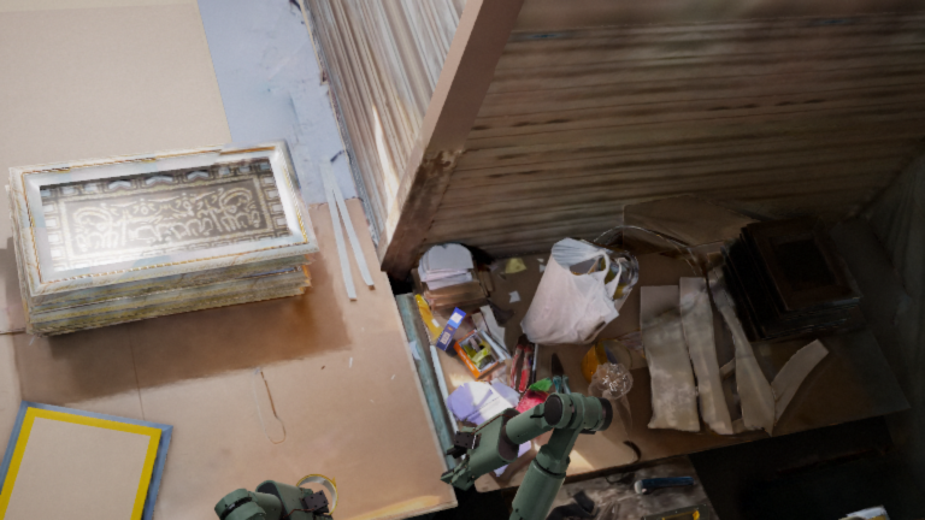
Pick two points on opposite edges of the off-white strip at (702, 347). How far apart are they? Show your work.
True size ≈ 37.4 cm
Opposite edges: (679, 285), (734, 433)
Size in the image = sqrt((734 - 679)^2 + (433 - 285)^2) = 158 px
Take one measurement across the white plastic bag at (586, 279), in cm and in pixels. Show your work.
True size ≈ 23.7 cm
Opposite edges: (560, 344), (601, 244)
Size in the image = sqrt((601 - 560)^2 + (344 - 244)^2) = 108 px
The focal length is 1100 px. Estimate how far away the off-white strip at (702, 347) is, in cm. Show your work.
Depth = focal length * true size / size in the image = 1100 * 37.4 / 158 = 260.4 cm
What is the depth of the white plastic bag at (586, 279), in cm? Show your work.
Depth = focal length * true size / size in the image = 1100 * 23.7 / 108 = 241.4 cm
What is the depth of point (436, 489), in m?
2.175
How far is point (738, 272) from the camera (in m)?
2.608
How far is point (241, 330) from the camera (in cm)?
224.4
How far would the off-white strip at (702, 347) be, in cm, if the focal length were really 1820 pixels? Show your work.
Depth = focal length * true size / size in the image = 1820 * 37.4 / 158 = 430.8 cm
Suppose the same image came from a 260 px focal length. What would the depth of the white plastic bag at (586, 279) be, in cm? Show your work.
Depth = focal length * true size / size in the image = 260 * 23.7 / 108 = 57.1 cm
